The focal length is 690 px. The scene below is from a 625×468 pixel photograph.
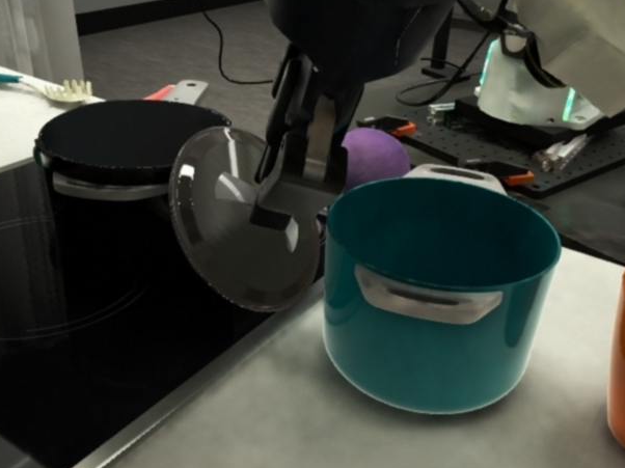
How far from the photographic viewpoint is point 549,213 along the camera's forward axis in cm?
83.4

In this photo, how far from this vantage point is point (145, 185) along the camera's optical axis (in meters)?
0.378

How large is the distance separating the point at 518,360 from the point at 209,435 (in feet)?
0.489

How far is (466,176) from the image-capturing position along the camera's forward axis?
397 mm

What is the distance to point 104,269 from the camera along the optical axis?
0.407 meters

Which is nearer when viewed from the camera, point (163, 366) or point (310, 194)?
point (310, 194)

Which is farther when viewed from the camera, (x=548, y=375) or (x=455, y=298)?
(x=548, y=375)

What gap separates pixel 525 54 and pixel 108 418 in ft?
0.784

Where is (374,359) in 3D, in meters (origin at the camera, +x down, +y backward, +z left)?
(0.058, -0.321, -0.029)

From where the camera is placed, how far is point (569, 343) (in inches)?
15.48

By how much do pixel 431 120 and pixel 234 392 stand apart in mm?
795

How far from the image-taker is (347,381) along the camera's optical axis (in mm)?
356

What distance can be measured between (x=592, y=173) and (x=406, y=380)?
0.711 metres

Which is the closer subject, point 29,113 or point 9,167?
point 9,167

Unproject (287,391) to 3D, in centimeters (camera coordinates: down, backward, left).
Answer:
(7.9, -34.7, 1.3)

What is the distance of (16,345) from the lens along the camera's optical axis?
1.183 feet

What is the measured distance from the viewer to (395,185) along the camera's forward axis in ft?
1.262
